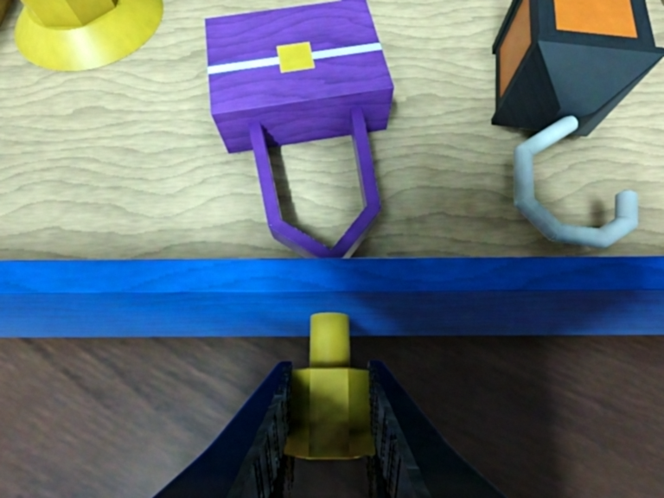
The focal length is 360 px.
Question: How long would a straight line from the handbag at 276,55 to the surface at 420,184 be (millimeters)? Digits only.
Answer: 65

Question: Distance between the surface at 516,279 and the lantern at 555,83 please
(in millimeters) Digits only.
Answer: 74

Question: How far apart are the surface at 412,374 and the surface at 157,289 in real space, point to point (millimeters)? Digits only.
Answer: 80

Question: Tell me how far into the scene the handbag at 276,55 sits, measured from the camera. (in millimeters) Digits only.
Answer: 120

